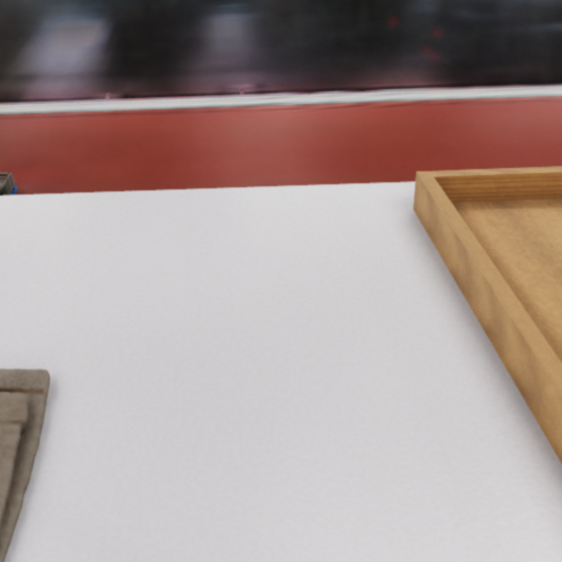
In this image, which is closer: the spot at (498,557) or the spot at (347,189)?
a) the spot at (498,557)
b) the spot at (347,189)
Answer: a) the spot at (498,557)
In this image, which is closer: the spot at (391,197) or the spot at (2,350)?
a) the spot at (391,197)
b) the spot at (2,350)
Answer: b) the spot at (2,350)
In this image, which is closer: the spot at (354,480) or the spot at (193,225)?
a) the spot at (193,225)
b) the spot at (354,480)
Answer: b) the spot at (354,480)
